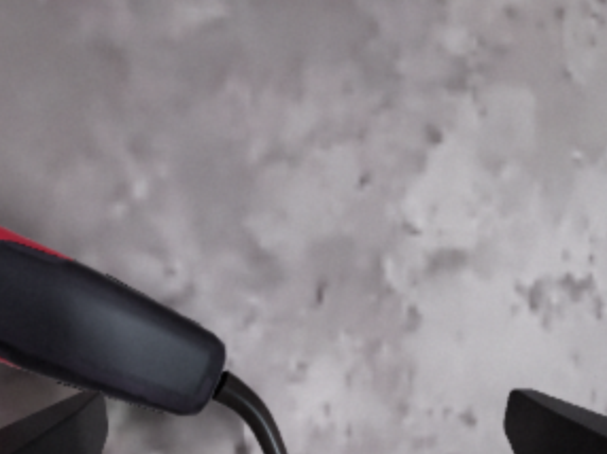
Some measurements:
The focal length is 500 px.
the spot at [11, 431] / the black cable at [266, 438] distance: 15.0 cm
the black cable at [266, 438] z-depth: 20.7 cm
distance camera to the spot at [11, 431]: 7.4 cm
